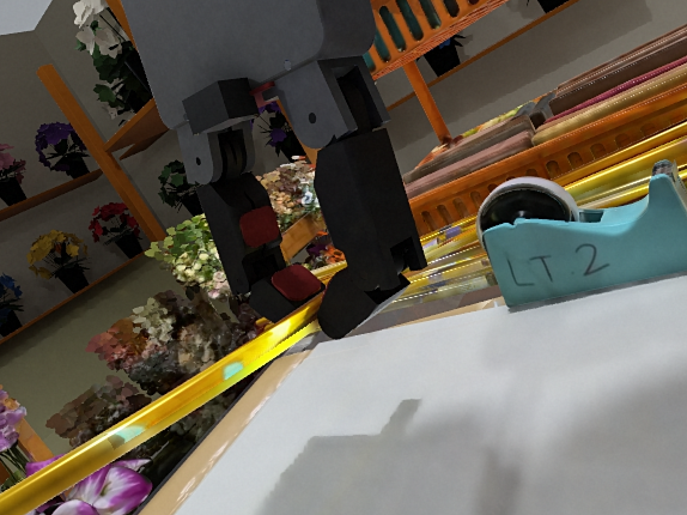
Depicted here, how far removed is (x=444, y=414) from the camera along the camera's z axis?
1.200 ft

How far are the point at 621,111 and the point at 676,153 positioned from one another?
0.11 metres

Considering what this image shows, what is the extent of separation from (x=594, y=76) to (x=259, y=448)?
648mm

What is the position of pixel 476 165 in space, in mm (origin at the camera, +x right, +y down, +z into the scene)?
(159, -109, 623)

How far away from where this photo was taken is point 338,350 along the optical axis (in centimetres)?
57.3

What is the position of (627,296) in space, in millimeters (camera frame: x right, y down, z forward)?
(209, 29, 385)

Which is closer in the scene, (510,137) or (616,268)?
(616,268)

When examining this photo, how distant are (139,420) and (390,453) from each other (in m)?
0.18

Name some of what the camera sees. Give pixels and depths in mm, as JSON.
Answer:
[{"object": "light blue tape dispenser", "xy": [543, 262], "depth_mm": 428}]

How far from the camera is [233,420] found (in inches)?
21.68

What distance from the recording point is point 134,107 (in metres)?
1.62

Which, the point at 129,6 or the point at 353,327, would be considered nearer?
the point at 353,327

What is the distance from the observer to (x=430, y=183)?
65.9 centimetres

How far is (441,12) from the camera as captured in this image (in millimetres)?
571

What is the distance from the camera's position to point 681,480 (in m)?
0.23

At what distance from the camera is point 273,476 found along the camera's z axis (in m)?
0.41

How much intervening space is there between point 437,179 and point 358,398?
321 millimetres

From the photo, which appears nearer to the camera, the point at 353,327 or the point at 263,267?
the point at 353,327
